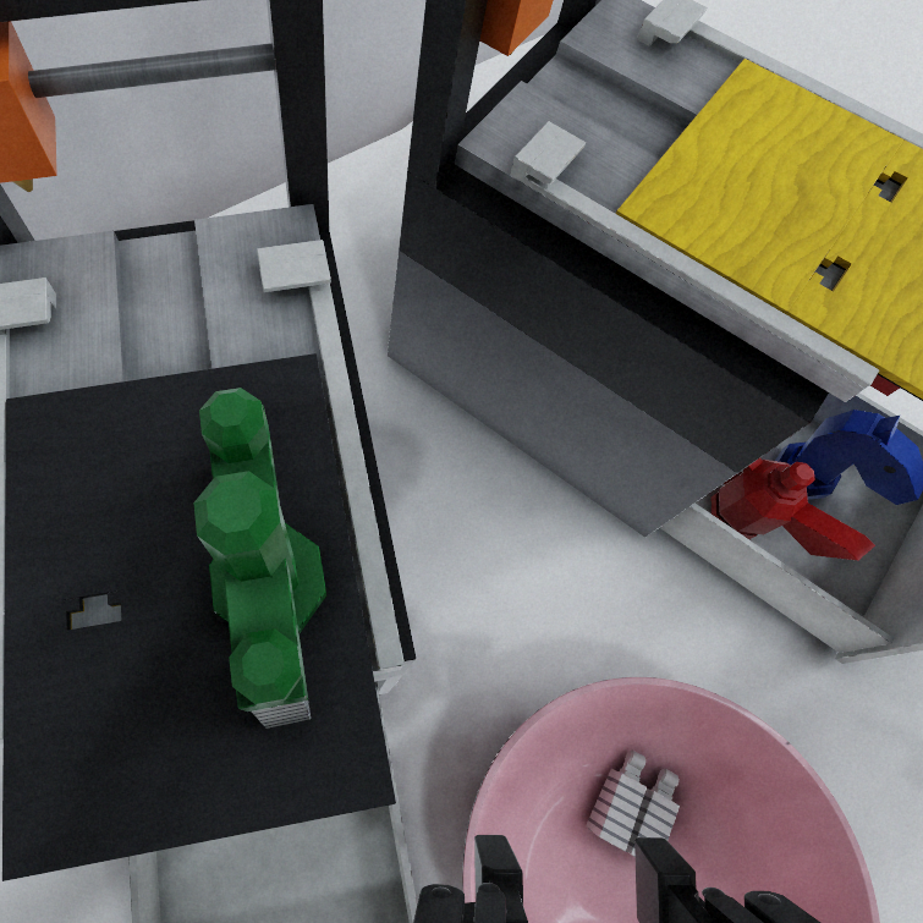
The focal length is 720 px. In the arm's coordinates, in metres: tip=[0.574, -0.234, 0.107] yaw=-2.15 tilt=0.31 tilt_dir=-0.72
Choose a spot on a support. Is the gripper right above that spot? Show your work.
Support: pixel (611, 811)
Going straight down, the gripper lands at: (477, 824)
Gap right in the image: about 0.062 m
Gap up in the image: about 0.004 m
Image right, in the arm's axes = (cos(yaw), sin(yaw)) = (cos(-2.15), sin(-2.15)) = (-0.547, -0.837)
Image up, in the arm's axes = (-sin(yaw), cos(yaw)) = (0.837, -0.547)
Move = gap right * image right + gap up * image up = 0.062 * (-0.547, -0.837) + 0.004 * (0.837, -0.547) = (-0.031, -0.054) m
New position = tip + move = (0.574, -0.234) + (-0.031, -0.054) = (0.543, -0.288) m
Length of the move = sqrt((-0.031)^2 + (-0.054)^2) = 0.062 m
Lined up (within 0.02 m)? 0.062 >= 0.02, so no
